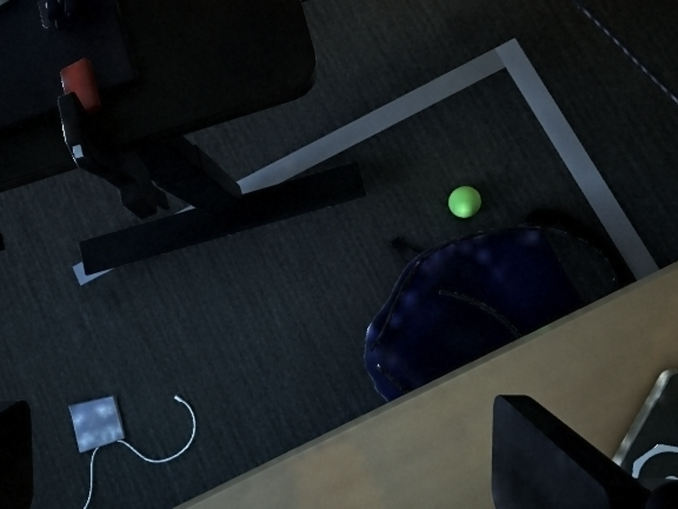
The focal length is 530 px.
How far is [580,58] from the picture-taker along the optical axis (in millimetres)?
1173

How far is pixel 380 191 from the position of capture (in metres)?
1.162

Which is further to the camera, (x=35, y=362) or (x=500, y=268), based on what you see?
(x=35, y=362)

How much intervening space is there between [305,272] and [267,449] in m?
0.385

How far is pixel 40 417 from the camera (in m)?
1.142

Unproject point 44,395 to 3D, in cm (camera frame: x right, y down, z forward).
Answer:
(-66.7, 31.9, 114.7)

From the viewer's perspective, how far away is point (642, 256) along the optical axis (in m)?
1.123

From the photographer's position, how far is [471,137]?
1165 millimetres

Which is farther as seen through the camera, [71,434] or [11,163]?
[71,434]

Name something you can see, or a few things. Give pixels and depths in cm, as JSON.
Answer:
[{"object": "dark bag", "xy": [449, 295], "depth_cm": 95.1}, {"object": "flat white square", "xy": [94, 422], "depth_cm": 112.9}, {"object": "green ball", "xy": [465, 205], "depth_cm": 109.0}]

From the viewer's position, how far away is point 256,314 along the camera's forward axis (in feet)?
3.759

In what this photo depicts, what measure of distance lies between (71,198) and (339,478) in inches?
41.45

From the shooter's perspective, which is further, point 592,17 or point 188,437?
point 188,437

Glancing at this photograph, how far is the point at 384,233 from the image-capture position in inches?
45.34

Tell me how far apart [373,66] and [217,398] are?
0.815 metres

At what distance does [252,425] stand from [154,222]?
0.485 meters

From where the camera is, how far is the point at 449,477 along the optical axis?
0.400 meters

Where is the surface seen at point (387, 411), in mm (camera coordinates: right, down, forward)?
(37, 121, 407)
